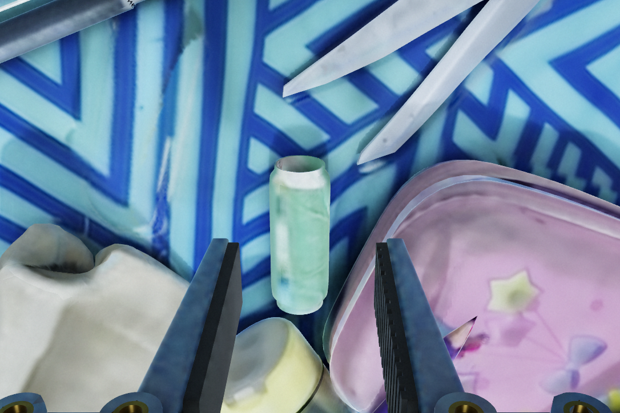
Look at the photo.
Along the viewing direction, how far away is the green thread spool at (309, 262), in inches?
8.9 in or so.
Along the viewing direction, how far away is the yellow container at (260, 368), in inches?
8.9 in or so.
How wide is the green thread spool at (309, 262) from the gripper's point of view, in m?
Probably around 0.021 m.
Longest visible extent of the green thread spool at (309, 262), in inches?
Looks like 2.3 in.
